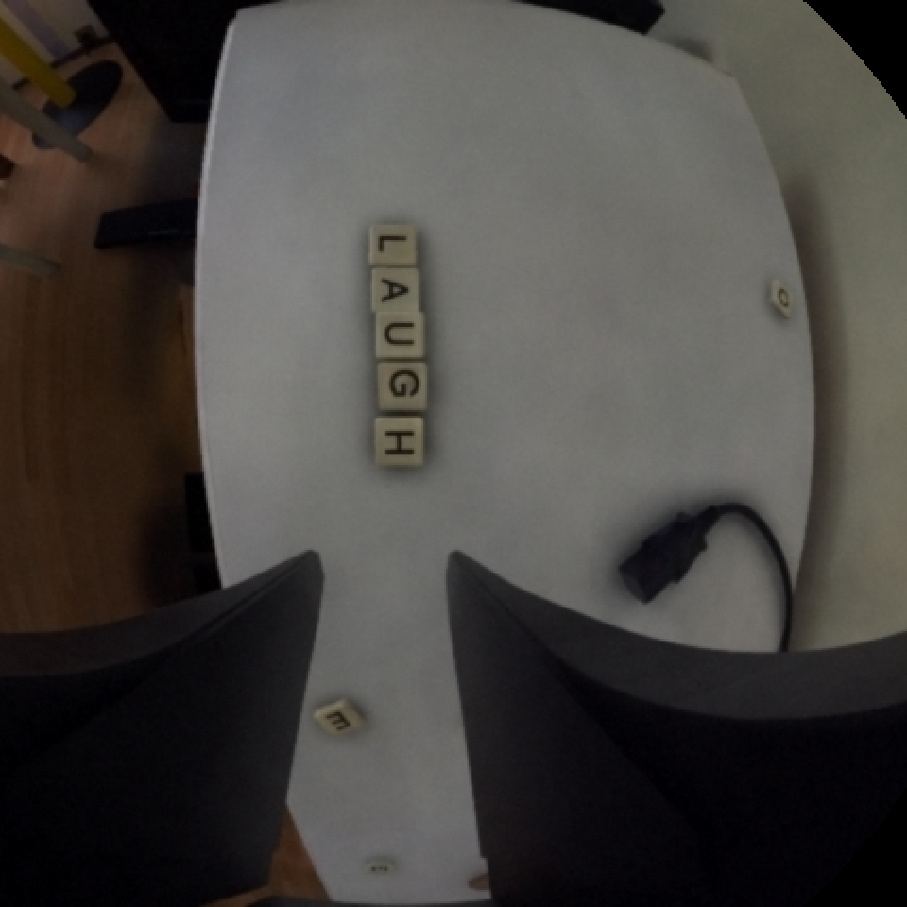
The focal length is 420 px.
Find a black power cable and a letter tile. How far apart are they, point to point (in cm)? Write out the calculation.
Black power cable: pixel (673, 550), depth ≈ 15.8 cm
Letter tile: pixel (390, 295), depth ≈ 15.6 cm
Difference in the image plane ≈ 16.6 cm
Depth difference = 15.8 − 15.6 = 0.2 cm
Total distance = √(difference in the image plane² + depth difference²) = √(16.6² + 0.2²) = 16.6 cm
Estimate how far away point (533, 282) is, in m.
0.163
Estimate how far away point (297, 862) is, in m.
0.923
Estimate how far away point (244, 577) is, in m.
0.171
